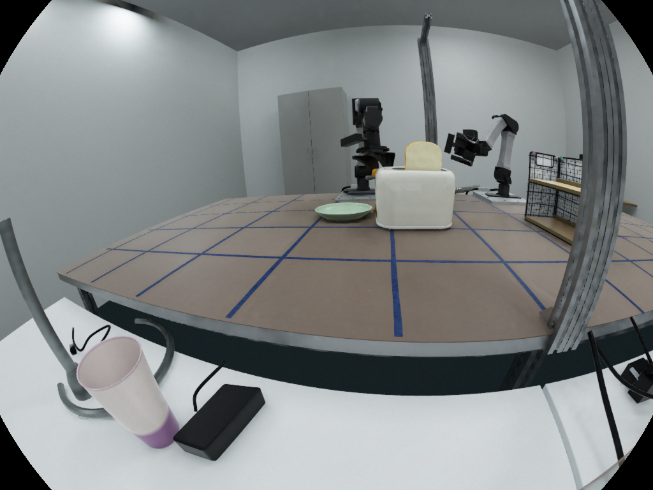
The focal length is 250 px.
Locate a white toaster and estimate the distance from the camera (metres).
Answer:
(409,202), 0.638 metres

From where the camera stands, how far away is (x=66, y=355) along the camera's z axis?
21.5 cm

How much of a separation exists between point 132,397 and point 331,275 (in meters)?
0.363

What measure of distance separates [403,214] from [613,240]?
518 mm

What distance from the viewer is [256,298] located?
39.0cm

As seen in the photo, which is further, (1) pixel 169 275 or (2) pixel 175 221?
(2) pixel 175 221

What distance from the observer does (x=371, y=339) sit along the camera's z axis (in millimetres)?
284

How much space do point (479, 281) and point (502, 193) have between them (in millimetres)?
971

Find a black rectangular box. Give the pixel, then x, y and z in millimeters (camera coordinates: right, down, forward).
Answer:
[219, 427], at (-118, 201, 212)

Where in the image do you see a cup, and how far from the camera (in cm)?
(110, 376), 19.5 cm

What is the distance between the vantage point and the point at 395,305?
348 millimetres

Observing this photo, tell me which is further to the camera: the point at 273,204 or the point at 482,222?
the point at 273,204

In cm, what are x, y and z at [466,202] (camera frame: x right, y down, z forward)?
(63.9, -19.4, 102.8)

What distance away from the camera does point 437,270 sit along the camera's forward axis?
43.9cm

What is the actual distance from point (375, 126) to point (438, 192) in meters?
0.284

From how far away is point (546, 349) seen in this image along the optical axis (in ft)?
0.766

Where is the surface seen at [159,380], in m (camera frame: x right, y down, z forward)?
(-0.256, 0.208, 0.292)

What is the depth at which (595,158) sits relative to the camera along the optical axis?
148 mm

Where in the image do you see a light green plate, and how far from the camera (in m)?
[333, 210], 0.930 m

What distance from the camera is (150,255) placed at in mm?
613

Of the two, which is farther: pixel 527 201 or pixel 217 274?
pixel 527 201
